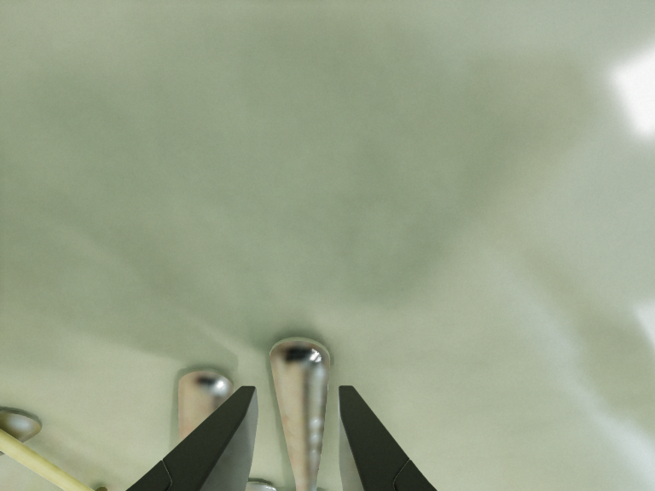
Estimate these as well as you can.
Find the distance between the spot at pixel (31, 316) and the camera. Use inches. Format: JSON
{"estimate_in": 4.6}
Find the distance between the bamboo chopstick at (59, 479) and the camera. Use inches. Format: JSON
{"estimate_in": 6.6}
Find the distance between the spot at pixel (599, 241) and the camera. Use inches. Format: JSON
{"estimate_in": 3.8}
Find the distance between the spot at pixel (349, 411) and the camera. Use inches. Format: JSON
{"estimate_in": 4.3}
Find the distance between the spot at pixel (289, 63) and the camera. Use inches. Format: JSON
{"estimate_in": 2.8}
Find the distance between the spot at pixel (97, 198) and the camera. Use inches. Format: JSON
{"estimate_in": 3.5}
